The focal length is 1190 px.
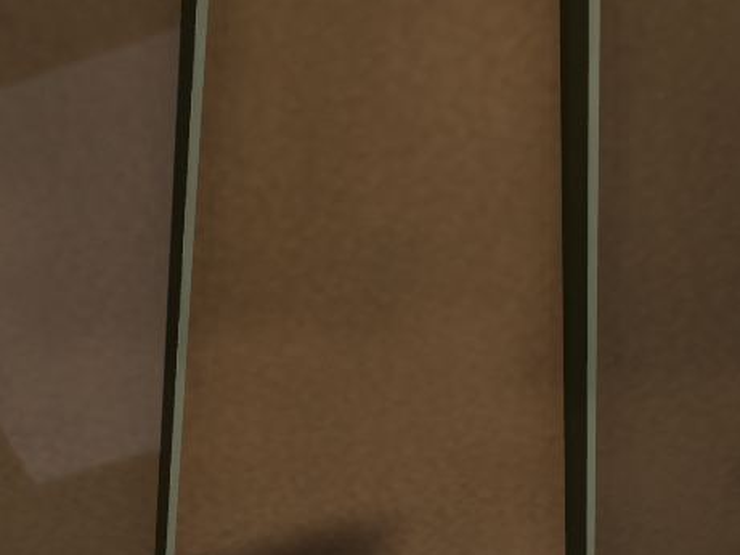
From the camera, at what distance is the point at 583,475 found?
116mm

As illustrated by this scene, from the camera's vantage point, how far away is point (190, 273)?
96 mm

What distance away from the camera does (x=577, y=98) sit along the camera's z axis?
0.091 meters

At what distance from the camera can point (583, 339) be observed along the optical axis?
0.348 feet

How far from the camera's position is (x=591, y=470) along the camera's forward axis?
116 mm

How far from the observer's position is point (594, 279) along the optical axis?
0.102 meters

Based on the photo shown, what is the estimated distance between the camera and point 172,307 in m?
0.097
